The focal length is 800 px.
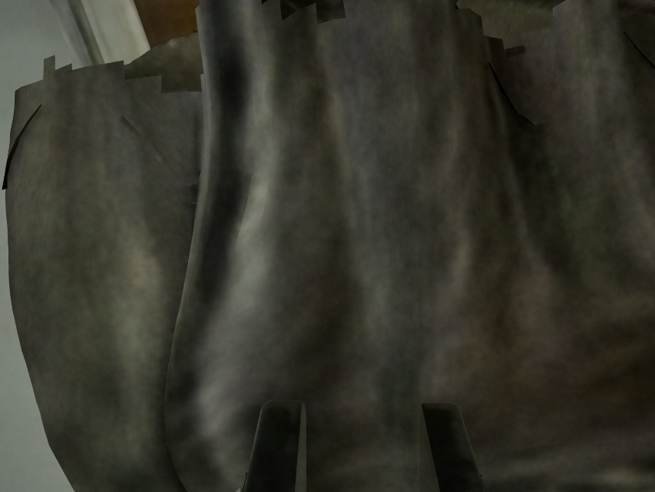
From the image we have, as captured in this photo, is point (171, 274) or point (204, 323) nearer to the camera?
point (204, 323)

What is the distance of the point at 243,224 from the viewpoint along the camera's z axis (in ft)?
0.43

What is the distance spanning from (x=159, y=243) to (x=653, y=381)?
0.10 meters

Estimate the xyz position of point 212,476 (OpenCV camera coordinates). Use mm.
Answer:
(-21, 42, 148)

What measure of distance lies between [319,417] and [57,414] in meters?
0.05

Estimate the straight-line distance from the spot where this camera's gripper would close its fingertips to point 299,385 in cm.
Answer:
1.7

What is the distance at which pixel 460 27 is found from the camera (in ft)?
0.47

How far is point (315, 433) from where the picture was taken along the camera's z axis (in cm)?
15.1

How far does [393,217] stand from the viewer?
0.14 meters

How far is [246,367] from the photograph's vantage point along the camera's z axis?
14.2cm

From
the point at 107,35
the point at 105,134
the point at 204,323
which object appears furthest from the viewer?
the point at 107,35

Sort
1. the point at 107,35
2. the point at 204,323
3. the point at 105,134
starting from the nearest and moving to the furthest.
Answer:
the point at 204,323 → the point at 105,134 → the point at 107,35

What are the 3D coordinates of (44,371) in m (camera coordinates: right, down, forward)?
(-0.054, 0.024, 0.155)

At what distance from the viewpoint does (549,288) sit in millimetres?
154

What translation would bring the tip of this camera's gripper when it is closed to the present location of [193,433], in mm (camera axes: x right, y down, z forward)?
(-30, -3, 3)

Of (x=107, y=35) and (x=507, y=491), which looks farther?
(x=107, y=35)

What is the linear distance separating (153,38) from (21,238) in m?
0.51

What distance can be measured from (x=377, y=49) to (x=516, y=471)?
87 millimetres

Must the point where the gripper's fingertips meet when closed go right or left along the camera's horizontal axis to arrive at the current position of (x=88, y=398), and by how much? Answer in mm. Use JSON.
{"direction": "left", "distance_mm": 51}

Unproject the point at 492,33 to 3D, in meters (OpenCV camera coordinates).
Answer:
(0.048, -0.062, 0.233)

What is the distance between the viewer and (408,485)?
0.16 metres

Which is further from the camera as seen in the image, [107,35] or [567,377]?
[107,35]

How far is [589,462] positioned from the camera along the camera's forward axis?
0.516 feet

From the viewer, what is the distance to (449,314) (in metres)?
0.14

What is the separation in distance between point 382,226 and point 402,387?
0.03 meters

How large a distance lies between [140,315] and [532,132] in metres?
0.09
